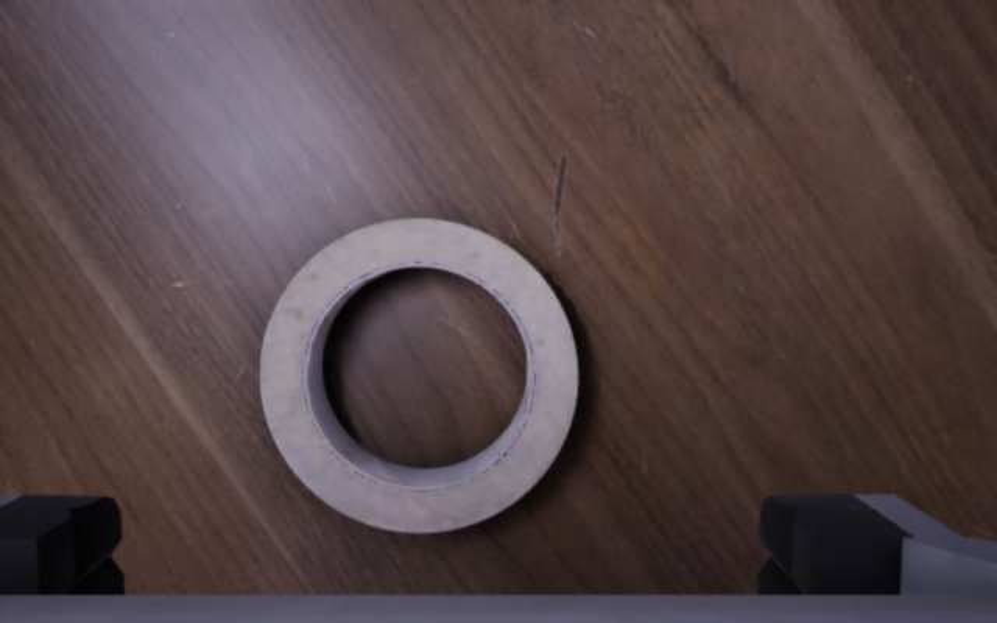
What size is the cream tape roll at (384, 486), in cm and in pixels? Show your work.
Real size: about 11.3 cm
Edges: (260, 375), (577, 375)
Apparent size = 577 - 260 = 317 px
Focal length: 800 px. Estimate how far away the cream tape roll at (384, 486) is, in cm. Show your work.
Depth = focal length * real size / apparent size = 800 * 11.3 / 317 = 28.5 cm
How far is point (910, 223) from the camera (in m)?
0.305
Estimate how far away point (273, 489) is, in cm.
31.1
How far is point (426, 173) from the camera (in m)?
0.302
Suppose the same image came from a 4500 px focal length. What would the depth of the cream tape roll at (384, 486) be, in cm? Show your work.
Depth = focal length * real size / apparent size = 4500 * 11.3 / 317 = 160.4 cm
